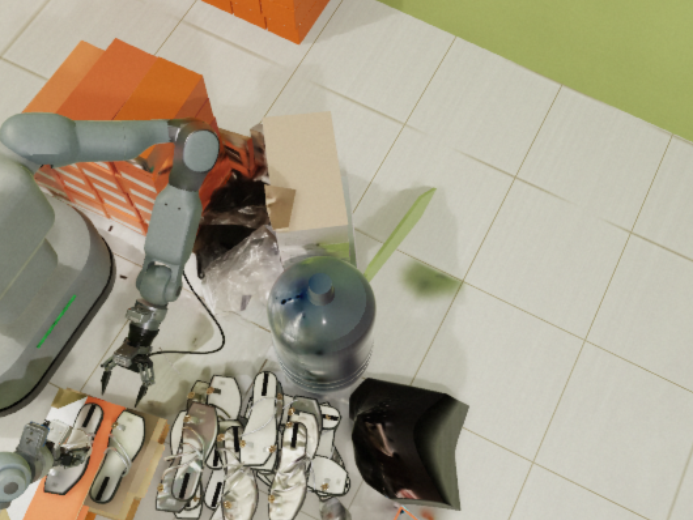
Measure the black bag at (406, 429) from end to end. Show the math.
Actual size ~ 31.4 cm
Opposite edges: (401, 504), (410, 385)
Apparent size = sqrt((410 - 401)**2 + (504 - 385)**2) = 119 px
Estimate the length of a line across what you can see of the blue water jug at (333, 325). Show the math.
Actual size ~ 25.6 cm
Opposite edges: (269, 325), (375, 325)
Apparent size = 375 - 269 = 106 px
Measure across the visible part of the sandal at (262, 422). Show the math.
Actual size ~ 24.4 cm
Opposite edges: (252, 466), (274, 373)
Apparent size = sqrt((274 - 252)**2 + (466 - 373)**2) = 96 px
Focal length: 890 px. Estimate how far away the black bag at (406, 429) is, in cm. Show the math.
Distance from the camera = focal length * actual size / apparent size = 890 * 31.4 / 119 = 234.8 cm
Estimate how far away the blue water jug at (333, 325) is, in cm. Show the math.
Distance from the camera = focal length * actual size / apparent size = 890 * 25.6 / 106 = 214.9 cm
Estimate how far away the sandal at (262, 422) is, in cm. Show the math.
Distance from the camera = focal length * actual size / apparent size = 890 * 24.4 / 96 = 226.2 cm
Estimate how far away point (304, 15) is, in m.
2.825
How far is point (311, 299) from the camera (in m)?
2.108
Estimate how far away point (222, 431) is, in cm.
234.1
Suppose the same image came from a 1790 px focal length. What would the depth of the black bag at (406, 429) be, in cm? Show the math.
Distance from the camera = focal length * actual size / apparent size = 1790 * 31.4 / 119 = 472.3 cm
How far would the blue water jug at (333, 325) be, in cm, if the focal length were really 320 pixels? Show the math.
Distance from the camera = focal length * actual size / apparent size = 320 * 25.6 / 106 = 77.3 cm
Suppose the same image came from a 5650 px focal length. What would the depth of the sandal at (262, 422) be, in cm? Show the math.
Distance from the camera = focal length * actual size / apparent size = 5650 * 24.4 / 96 = 1436.0 cm
